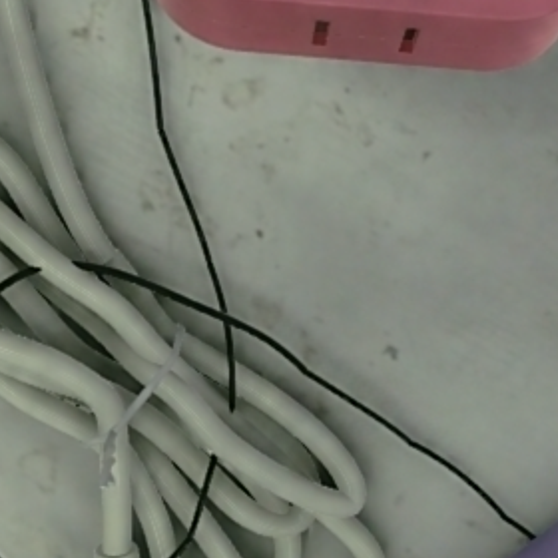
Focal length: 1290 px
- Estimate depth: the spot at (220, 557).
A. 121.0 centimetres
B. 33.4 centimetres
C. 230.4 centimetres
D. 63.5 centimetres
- B
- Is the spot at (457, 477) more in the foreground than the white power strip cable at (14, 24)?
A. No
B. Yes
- A
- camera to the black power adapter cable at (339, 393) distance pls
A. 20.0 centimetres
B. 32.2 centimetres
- B
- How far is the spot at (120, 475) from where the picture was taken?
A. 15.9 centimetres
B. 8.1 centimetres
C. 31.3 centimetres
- C
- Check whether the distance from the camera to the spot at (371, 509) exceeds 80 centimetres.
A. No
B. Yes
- A
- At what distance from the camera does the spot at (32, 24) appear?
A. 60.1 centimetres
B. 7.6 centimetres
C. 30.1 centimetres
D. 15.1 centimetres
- C
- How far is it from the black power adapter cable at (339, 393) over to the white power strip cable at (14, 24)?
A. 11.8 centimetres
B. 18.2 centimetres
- A
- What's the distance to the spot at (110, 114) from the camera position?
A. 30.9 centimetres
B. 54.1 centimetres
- A
